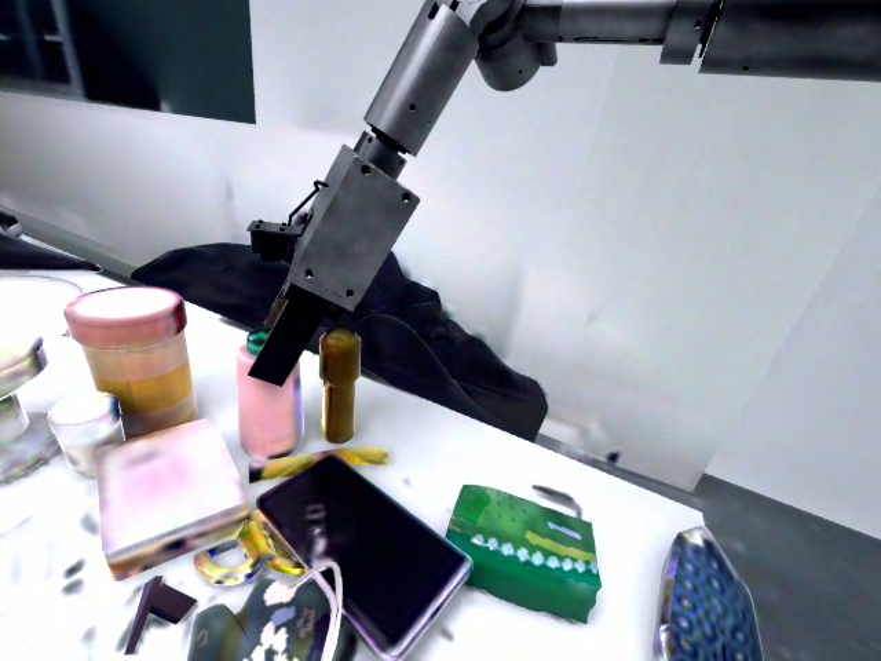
the green packet aperture needed	70 mm
range to the black phone seen at (388, 590)	236 mm
the green packet length	106 mm
line length the golden brown cylinder seen at (339, 409) to the black phone seen at (388, 590)	159 mm
greater camera distance (the green packet, the golden brown cylinder seen at (339, 409))	The golden brown cylinder
